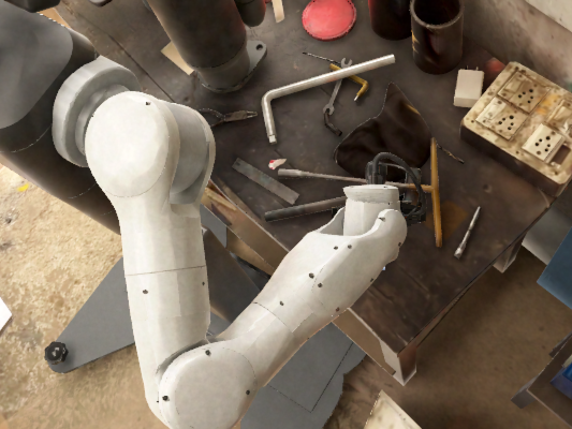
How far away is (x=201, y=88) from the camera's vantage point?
1342 millimetres

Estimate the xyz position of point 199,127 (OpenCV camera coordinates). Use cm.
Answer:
(-10.2, -10.3, 78.8)

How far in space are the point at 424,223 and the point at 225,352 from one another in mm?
530

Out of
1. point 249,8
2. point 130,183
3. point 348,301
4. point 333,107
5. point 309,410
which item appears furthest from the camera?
point 309,410

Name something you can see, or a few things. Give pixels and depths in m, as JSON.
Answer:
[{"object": "red lid", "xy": [323, 14], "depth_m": 1.342}, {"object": "black can", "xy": [443, 37], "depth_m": 1.151}, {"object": "dirty cream socket board", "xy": [533, 147], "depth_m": 1.107}]

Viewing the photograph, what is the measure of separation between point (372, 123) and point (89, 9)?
70.0 cm

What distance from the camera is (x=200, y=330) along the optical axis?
0.749 m

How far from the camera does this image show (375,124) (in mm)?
1211

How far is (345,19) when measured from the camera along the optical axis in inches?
52.29

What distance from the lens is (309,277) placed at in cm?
79.9

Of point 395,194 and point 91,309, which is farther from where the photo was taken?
point 91,309

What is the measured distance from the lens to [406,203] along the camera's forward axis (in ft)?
3.392

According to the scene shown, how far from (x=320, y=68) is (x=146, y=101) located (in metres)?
0.645

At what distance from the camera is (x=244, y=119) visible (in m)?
1.290

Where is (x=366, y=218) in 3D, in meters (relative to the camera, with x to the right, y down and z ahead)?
(0.103, 0.005, 0.852)

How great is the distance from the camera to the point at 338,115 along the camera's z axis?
126.3 cm

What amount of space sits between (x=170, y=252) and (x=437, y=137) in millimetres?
648

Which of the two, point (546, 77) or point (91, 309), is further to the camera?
point (91, 309)
